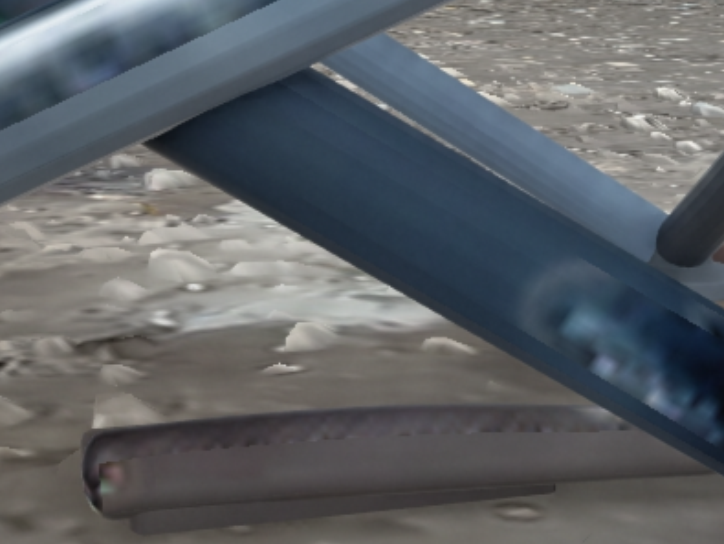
What is the depth value of the surface at (121, 140)?
(A) 73 mm (B) 147 mm (C) 18 mm (D) 36 mm
B
how much behind the surface at (224, 94) is the surface at (198, 524)
(A) 443 mm (B) 92 mm (C) 42 mm (D) 202 mm
B
What's the range from the camera to the surface at (393, 229)?
(A) 151 mm (B) 442 mm (C) 88 mm (D) 258 mm
A
What depth would a depth sensor at the camera report for the surface at (616, 295)?
(A) 55 mm (B) 78 mm (C) 153 mm (D) 109 mm
C
What depth does the camera see the surface at (145, 6) at?
(A) 142 mm (B) 283 mm
A
Could you estimate how far the surface at (448, 231) is from the camera?
(A) 261 mm (B) 151 mm
B
